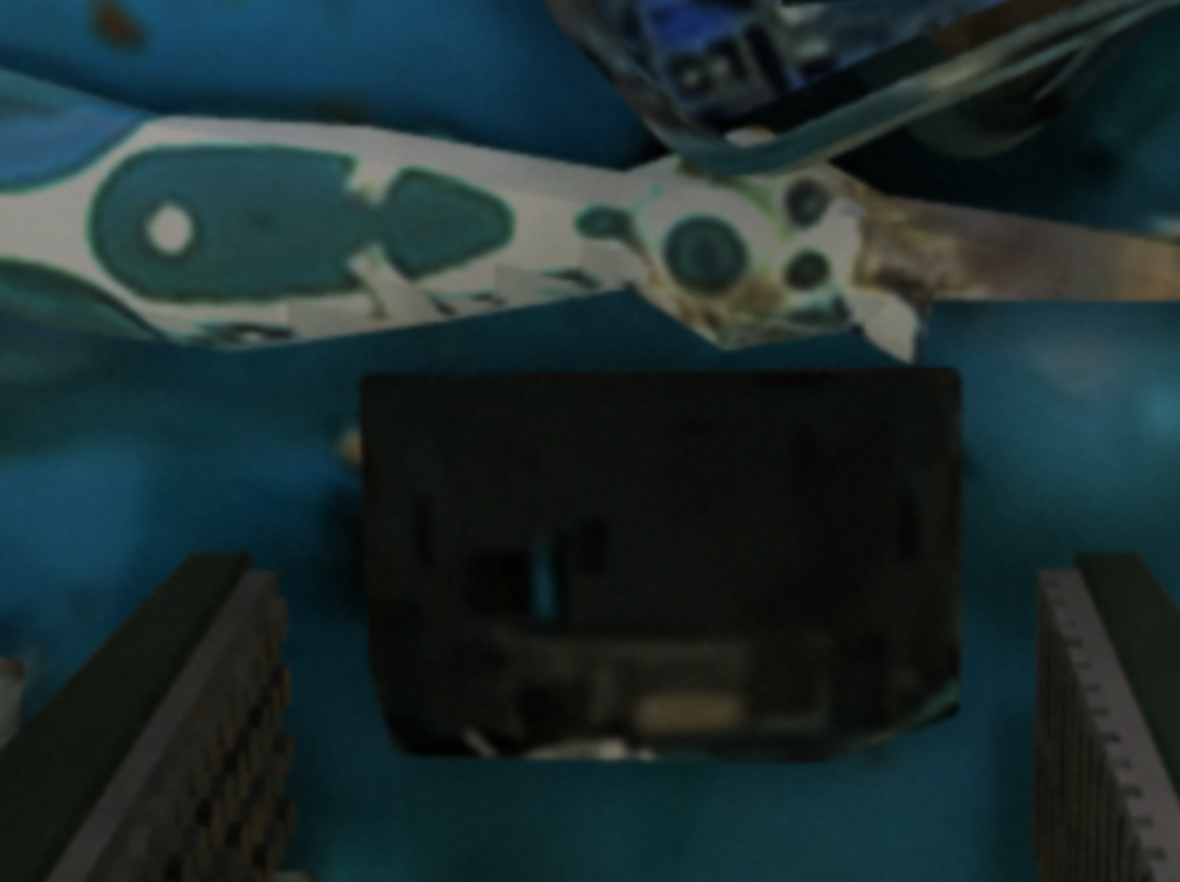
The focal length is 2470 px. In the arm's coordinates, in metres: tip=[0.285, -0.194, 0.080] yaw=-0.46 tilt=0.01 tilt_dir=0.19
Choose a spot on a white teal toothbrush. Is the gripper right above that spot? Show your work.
White teal toothbrush: at (131, 253)
Spot straight below the gripper: (669, 640)
Gap right in the image: about -0.040 m
Gap up in the image: about 0.034 m
Image right, in the arm's axes = (cos(yaw), sin(yaw)) = (cos(-0.46), sin(-0.46)) = (0.896, -0.444)
Image up, in the arm's axes = (-sin(yaw), cos(yaw)) = (0.444, 0.896)
Move = gap right * image right + gap up * image up = -0.040 * (0.896, -0.444) + 0.034 * (0.444, 0.896) = (-0.021, 0.048) m
New position = tip + move = (0.285, -0.194) + (-0.021, 0.048) = (0.264, -0.146) m
Distance to move = sqrt((-0.021)^2 + 0.048^2) = 0.052 m
Lined up (within 0.02 m)? 0.052 >= 0.02, so no
